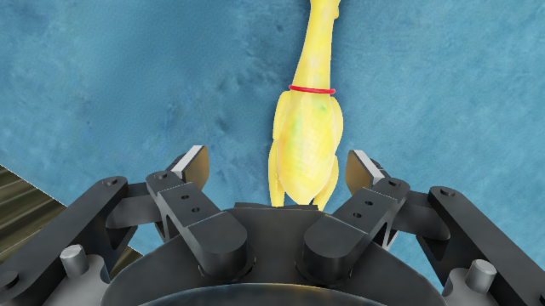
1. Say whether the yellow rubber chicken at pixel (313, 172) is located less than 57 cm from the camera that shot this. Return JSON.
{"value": true}
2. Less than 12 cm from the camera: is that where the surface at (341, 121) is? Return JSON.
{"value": false}
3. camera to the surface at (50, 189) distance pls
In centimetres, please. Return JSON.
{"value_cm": 33.9}
